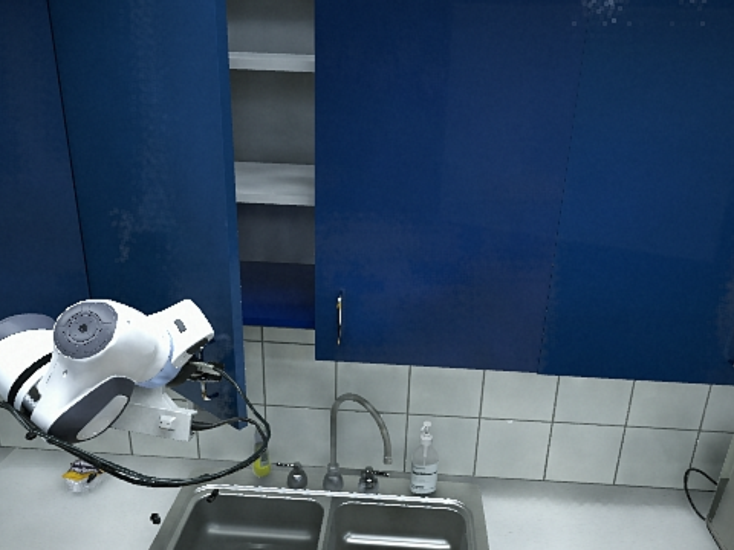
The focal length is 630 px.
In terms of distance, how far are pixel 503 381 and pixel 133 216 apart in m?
1.06

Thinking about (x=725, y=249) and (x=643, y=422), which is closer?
(x=725, y=249)

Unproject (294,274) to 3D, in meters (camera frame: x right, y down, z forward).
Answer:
(-0.176, -0.002, 1.535)

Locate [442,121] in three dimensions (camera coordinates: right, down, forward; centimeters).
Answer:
(13.4, -27.2, 110.6)

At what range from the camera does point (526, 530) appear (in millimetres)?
1628

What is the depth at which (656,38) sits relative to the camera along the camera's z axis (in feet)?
3.37

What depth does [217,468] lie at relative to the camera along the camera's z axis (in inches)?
72.19

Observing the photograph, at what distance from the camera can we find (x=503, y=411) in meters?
1.74

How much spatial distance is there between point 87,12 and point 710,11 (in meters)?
1.01

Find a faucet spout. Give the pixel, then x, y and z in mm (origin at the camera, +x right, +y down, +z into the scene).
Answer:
(354, 397), at (-32, 313, 1599)

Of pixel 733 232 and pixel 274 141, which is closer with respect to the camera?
pixel 733 232

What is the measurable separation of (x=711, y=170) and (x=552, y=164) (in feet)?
0.92

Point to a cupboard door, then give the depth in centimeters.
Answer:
(649, 228), 114.3 centimeters

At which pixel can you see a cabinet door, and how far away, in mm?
[396, 187], 1155 mm

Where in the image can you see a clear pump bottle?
[418, 475]

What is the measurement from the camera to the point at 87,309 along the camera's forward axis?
2.353 feet

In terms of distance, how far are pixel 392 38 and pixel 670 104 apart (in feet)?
1.61

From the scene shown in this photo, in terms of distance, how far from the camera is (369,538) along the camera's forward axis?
174.3 centimetres

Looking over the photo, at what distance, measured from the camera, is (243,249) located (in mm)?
1604

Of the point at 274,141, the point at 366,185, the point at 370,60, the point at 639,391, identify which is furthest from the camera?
the point at 639,391

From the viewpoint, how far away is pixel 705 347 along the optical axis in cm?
121.9
